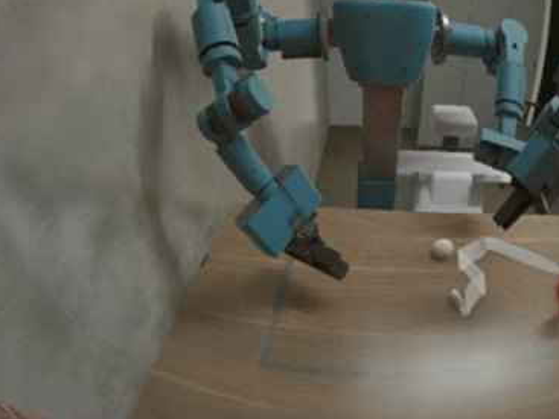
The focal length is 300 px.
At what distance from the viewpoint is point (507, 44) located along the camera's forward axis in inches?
20.91

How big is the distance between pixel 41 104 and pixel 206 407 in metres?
0.55

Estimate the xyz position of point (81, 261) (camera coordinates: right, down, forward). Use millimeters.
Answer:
(-303, 83, 379)

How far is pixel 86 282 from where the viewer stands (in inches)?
15.21

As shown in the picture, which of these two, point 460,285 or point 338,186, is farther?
point 338,186

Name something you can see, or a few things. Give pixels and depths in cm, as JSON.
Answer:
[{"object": "white folded strip", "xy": [477, 278], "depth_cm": 57.0}]

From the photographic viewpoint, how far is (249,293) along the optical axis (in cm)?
65.7

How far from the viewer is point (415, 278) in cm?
61.8

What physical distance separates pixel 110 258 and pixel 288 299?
1.233 ft

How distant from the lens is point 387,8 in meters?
0.58

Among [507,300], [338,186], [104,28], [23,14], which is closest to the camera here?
[23,14]

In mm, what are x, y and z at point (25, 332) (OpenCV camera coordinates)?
(-339, 167, 267)

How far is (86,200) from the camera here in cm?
38.7

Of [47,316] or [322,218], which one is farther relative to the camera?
[322,218]

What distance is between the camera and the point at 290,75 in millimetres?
1478

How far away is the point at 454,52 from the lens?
651 millimetres

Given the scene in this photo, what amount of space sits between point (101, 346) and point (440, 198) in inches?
44.06

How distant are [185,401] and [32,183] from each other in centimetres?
45.1
